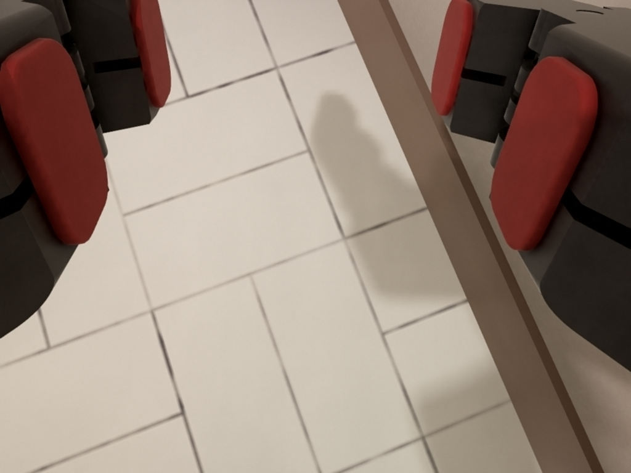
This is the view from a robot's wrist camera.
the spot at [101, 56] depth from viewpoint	11 cm
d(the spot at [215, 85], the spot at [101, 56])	34 cm
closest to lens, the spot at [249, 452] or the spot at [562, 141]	The spot at [562, 141]
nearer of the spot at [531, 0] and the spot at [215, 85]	The spot at [531, 0]
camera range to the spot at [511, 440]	38 cm
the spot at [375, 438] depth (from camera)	37 cm
